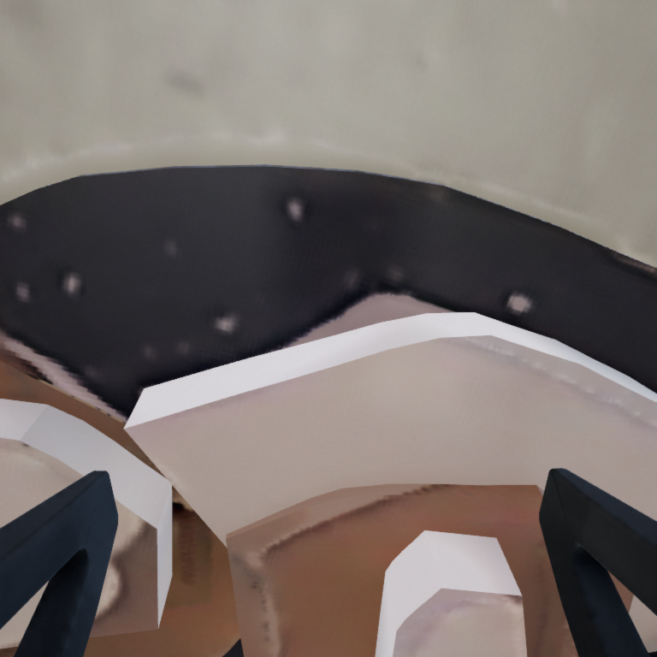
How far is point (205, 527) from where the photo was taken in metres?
0.250

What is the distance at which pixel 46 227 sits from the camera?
195mm

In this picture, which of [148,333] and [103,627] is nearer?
[148,333]

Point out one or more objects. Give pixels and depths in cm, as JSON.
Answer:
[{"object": "black sheet", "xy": [106, 264], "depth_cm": 20.1}]

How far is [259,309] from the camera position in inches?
8.30

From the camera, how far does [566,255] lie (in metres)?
0.209

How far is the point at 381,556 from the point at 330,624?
0.140 ft

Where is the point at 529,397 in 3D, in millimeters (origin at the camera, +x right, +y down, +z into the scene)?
(75, 26, 207)

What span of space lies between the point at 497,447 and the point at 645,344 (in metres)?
0.076

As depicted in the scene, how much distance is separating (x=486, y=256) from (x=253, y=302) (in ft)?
0.292

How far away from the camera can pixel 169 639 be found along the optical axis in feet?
0.911

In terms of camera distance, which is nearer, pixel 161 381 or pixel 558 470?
pixel 558 470

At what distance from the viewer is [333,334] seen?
21.7cm

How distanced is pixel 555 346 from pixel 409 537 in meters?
0.094

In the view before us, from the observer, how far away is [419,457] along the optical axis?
212mm

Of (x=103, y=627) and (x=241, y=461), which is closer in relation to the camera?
(x=241, y=461)

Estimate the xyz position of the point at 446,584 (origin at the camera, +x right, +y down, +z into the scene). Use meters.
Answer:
(0.041, 0.090, 0.194)

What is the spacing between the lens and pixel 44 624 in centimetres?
9.4
